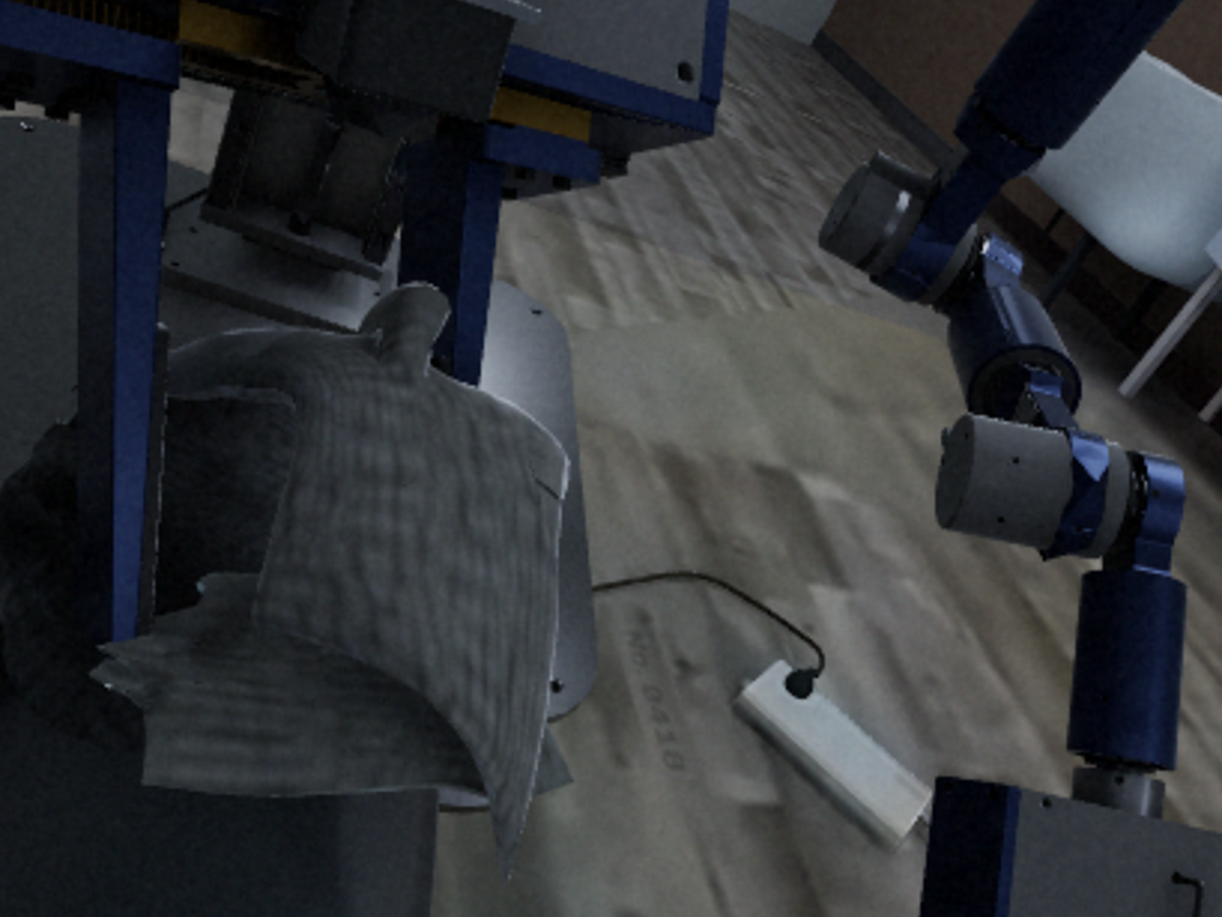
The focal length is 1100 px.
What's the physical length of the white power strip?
It's 9.4 inches long.
